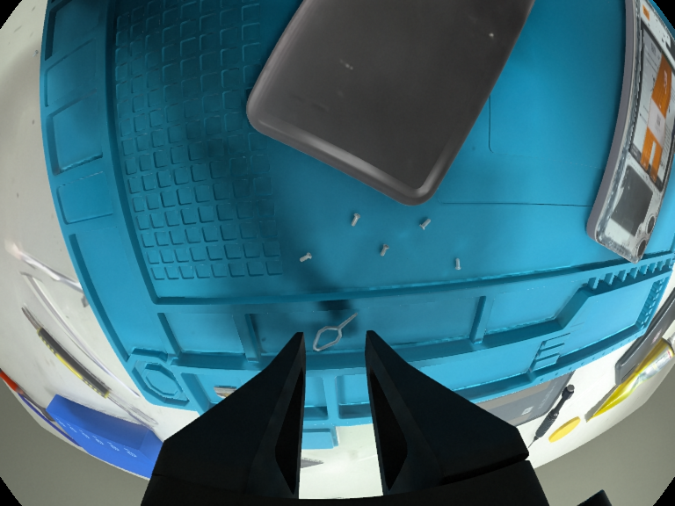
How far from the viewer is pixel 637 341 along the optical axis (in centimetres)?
15.8

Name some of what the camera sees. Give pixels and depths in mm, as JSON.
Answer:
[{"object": "open phone", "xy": [637, 162], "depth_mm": 79}, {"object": "yellow glue tube", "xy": [620, 393], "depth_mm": 185}]

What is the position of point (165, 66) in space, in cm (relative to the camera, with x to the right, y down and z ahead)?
(-6.2, -6.7, 7.1)

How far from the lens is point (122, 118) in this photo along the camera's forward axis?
0.252ft

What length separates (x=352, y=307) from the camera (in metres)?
0.110

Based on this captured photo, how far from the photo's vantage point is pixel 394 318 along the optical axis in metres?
0.119

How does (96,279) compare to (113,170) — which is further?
(96,279)

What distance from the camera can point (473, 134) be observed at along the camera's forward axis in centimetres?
8.7

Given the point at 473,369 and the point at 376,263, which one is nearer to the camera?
the point at 376,263

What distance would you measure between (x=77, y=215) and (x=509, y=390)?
25.6 centimetres

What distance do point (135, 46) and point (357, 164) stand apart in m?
0.100

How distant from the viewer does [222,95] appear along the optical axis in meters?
0.078

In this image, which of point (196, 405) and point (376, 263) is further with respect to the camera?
point (196, 405)

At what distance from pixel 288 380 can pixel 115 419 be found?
24.3 cm

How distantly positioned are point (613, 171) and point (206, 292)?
20.0cm

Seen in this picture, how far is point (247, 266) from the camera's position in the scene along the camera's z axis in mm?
106

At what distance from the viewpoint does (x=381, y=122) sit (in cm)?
8.0

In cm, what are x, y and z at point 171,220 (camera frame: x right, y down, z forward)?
(-6.6, -1.3, 9.7)
